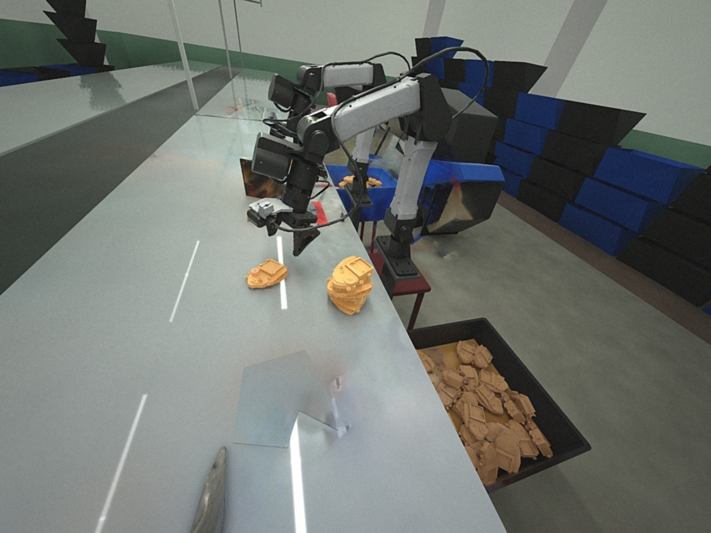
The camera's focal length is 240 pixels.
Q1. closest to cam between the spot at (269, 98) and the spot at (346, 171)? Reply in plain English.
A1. Pretty sure it's the spot at (269, 98).

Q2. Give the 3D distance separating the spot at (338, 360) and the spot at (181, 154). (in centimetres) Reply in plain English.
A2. Approximately 132.9 cm.

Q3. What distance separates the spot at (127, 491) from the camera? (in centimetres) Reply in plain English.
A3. Somewhere near 31.2 cm.

